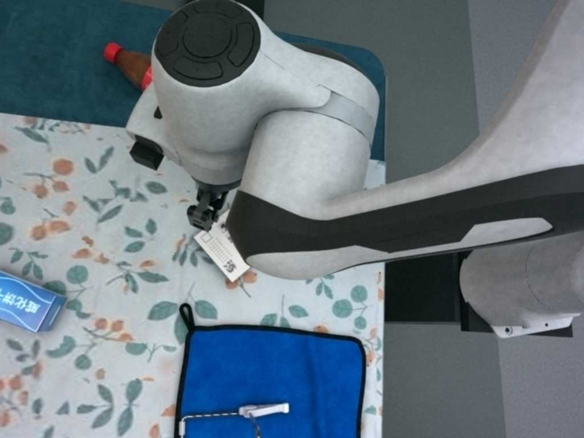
> Please give distance of the wire rack located at (246, 411) from pixel (569, 377). (in mm)
about 1461 millimetres
> Need the camera-distance difference: pixel (332, 284) minus the wire rack located at (246, 411). (in mm)
about 104 millimetres
> is pixel (569, 377) behind pixel (567, 196) depth-wise
(yes/no)
yes
> what is distance of pixel (514, 11) to the camera
(in mm)
about 1907 millimetres
> What distance is pixel (347, 134) from the camera at in mm?
about 312 millimetres
